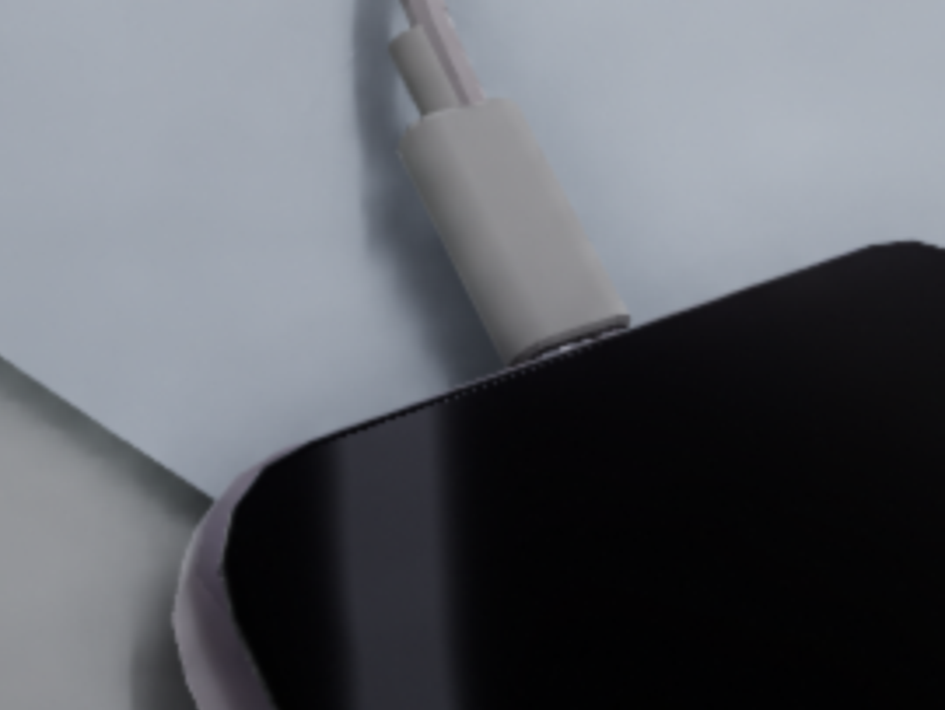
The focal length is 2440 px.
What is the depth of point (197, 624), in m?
0.161
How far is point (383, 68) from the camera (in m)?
0.204
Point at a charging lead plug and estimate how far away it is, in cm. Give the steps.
Pixel: (495, 208)
Edge pixels: (434, 221), (548, 162)
Span in pixels = √((548 - 434)² + (221 - 162)²) = 128 px
Real span ≈ 1.0 cm
Distance = focal length × real span / span in pixels = 2440 × 1.0 / 128 = 19.1 cm
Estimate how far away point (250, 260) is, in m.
0.188
